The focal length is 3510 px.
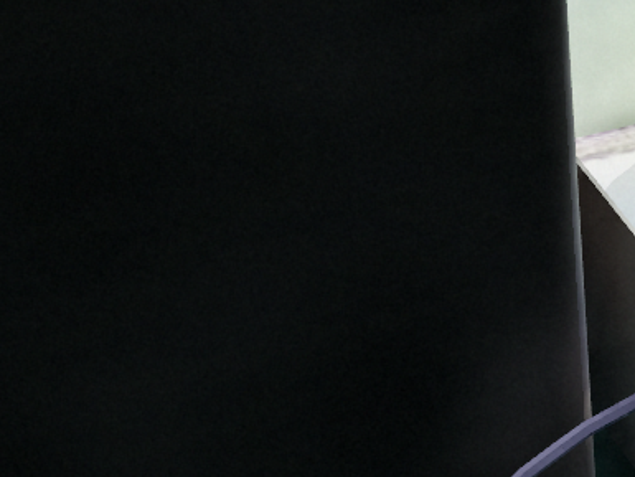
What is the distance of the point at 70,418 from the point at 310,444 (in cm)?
2.7

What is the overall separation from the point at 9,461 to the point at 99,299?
22 millimetres

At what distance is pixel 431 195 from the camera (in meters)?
0.374

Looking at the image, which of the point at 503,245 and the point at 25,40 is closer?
the point at 25,40

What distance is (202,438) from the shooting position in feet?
1.256

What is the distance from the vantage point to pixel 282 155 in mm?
368

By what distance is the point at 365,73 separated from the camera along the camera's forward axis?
0.365 m

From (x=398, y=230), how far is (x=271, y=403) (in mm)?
24

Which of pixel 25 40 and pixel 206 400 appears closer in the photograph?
pixel 25 40

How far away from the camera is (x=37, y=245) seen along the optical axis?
0.367 m

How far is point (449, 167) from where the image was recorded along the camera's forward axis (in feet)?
1.223

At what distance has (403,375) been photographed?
38.4cm

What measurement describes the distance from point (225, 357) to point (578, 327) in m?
0.040

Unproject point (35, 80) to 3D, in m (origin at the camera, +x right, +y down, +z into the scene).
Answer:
(-0.029, -0.016, 0.358)

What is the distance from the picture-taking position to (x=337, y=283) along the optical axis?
1.237ft

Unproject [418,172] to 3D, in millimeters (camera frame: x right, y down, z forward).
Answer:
(11, -7, 372)

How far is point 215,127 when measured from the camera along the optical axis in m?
0.365

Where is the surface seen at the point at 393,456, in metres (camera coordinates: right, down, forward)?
(0.008, 0.024, 0.389)

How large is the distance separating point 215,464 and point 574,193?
4.9 centimetres

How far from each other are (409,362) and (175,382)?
0.026m
